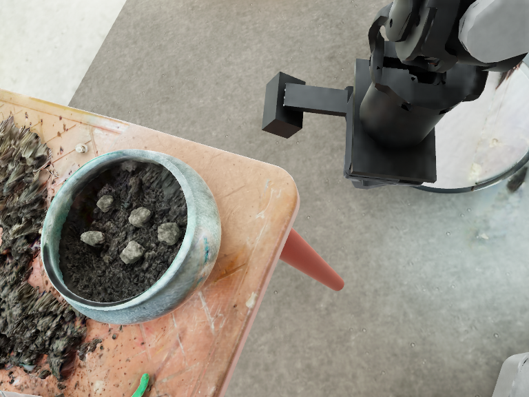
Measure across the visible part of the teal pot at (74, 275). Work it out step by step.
True size ≈ 23.5 cm
Opposite edges: (66, 301), (196, 171)
Size in pixels = √((196 - 66)² + (301 - 171)²) = 184 px
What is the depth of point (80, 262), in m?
0.665
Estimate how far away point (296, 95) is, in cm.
34.7
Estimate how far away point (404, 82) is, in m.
0.297
